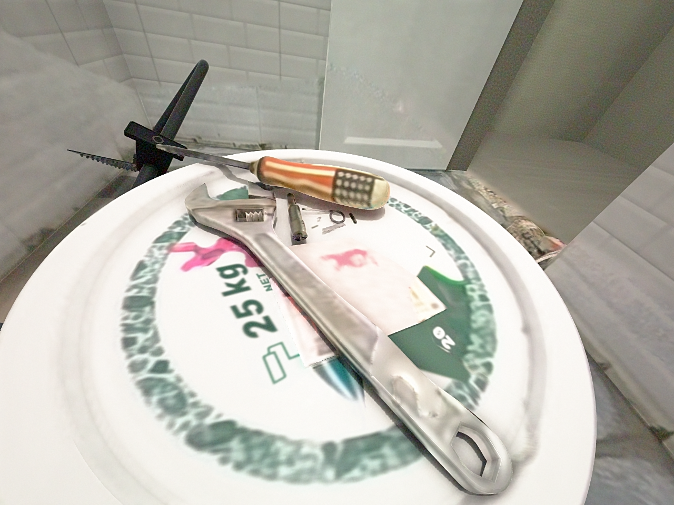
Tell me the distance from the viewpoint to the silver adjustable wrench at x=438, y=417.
10.0 centimeters
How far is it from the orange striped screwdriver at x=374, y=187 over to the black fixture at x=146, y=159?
37.4 centimeters
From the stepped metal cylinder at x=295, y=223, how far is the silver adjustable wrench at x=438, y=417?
14.4 centimeters
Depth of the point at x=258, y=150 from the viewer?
103.8 centimeters
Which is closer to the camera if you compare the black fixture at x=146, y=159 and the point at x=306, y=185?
The point at x=306, y=185
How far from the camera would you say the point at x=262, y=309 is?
14.7 centimeters
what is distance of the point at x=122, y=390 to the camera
10.4 centimeters
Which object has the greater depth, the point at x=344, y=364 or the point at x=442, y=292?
The point at x=442, y=292
